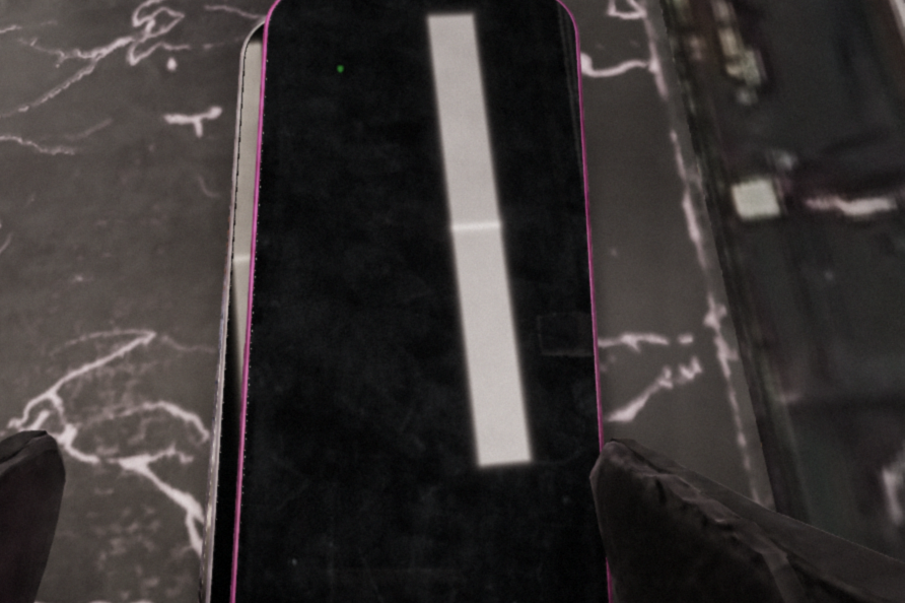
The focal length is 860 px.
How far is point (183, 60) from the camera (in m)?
0.250
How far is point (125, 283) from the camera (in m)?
0.228
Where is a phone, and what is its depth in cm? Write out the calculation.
Position in the image: (406, 492)
Endpoints: (245, 337), (597, 340)
Span in pixels = √((597 − 245)² + (340 − 337)²) = 352 px
Physical span ≈ 7.1 cm
Depth = focal length × physical span ÷ span in pixels = 860 × 7.1 ÷ 352 = 17.3 cm
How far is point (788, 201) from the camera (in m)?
0.230
